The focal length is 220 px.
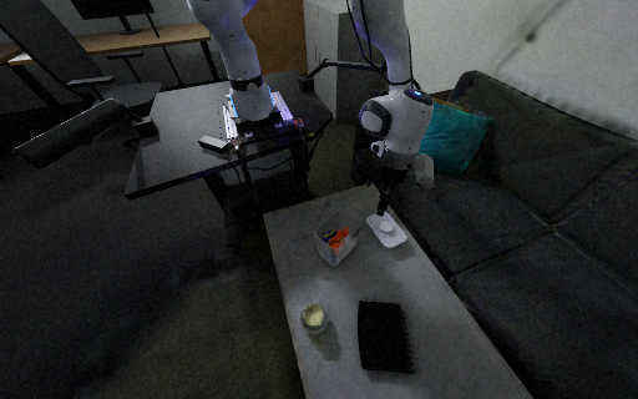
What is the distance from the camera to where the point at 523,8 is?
3.348ft

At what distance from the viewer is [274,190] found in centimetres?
125.5

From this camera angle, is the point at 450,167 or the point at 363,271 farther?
the point at 450,167

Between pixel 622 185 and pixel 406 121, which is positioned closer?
pixel 406 121

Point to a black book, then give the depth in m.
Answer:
(379, 328), 0.650 m

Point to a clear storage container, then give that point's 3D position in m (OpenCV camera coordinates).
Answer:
(342,218), at (0.089, 0.074, 0.833)

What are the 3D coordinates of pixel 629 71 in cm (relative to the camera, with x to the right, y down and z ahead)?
(114.2, -46.9, 79.5)

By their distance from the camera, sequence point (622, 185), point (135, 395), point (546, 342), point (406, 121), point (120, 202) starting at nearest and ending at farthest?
point (406, 121) < point (546, 342) < point (622, 185) < point (135, 395) < point (120, 202)

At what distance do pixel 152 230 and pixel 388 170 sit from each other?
1.62 meters

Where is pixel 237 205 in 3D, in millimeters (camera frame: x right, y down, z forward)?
(-449, 31, 1192)

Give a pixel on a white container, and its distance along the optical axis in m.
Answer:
[385,226], 0.856 m

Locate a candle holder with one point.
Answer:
[314,319]

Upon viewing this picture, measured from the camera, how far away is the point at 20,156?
326 millimetres

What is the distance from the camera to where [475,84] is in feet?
3.68

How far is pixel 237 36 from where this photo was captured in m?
0.61

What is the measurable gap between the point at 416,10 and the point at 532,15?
2.703 feet

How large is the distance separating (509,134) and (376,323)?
103.9 cm

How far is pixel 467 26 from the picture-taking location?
1.28m

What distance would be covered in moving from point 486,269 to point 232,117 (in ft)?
3.75

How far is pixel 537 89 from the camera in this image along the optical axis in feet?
3.46

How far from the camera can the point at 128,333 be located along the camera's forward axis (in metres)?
1.08
